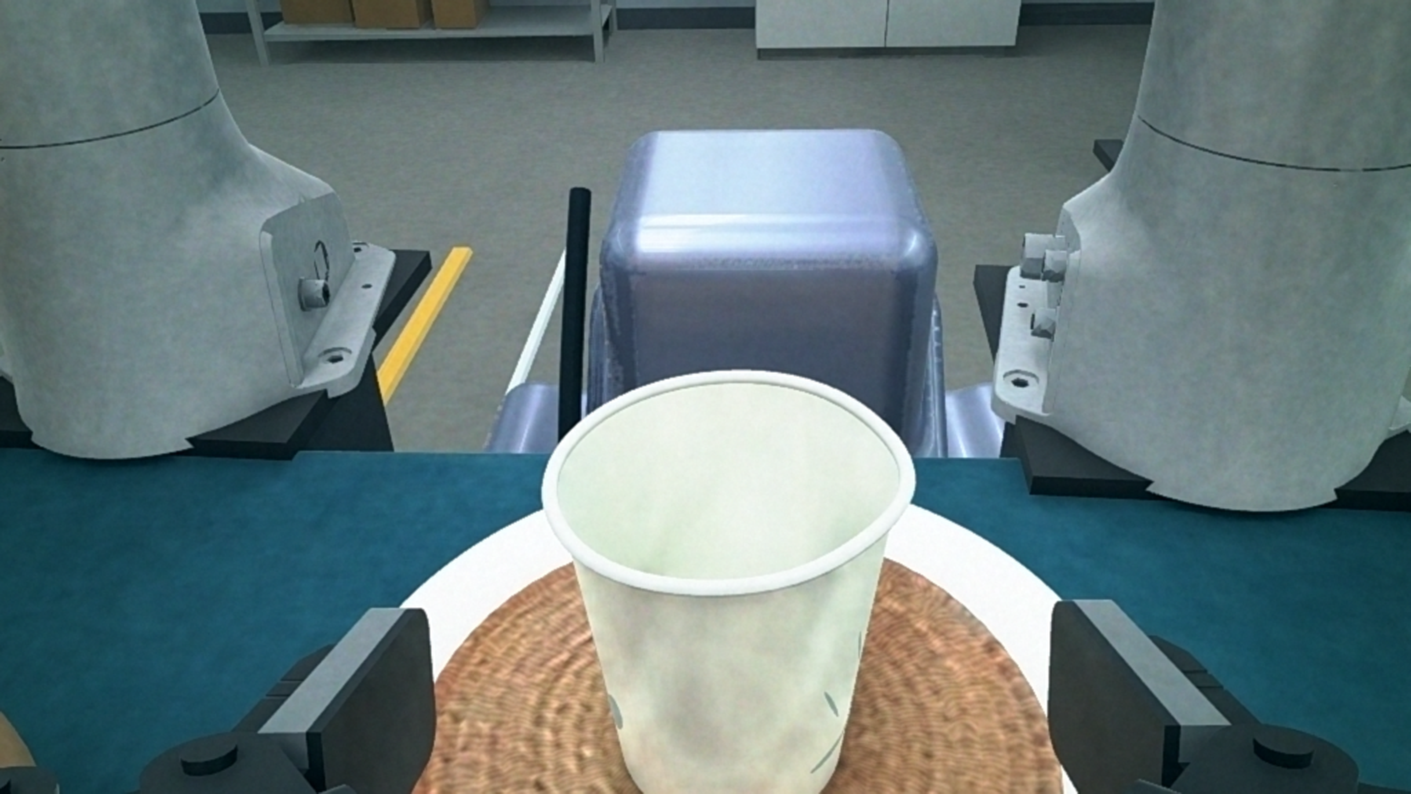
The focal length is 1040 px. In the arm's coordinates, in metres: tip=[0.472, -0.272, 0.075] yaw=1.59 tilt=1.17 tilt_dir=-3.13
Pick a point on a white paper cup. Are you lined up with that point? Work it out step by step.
White paper cup: at (798, 507)
Spot straight below the gripper: below the picture
Gap right in the picture ~ 0.016 m
Gap up in the picture ~ 0.090 m
Picture right, in the arm's axes = (cos(yaw), sin(yaw)) = (cos(1.59), sin(1.59)) = (-0.019, 1.000)
Picture up, in the arm's axes = (-sin(yaw), cos(yaw)) = (-1.000, -0.019)
Move = gap right * picture right + gap up * picture up = 0.016 * (-0.019, 1.000) + 0.090 * (-1.000, -0.019) = (-0.090, 0.014) m
Goal = tip + move = (0.472, -0.272) + (-0.090, 0.014) = (0.382, -0.258) m
Length of the move = sqrt((-0.090)**2 + 0.014**2) = 0.091 m
Lined up (within 0.02 m)? 0.091 >= 0.02, so no
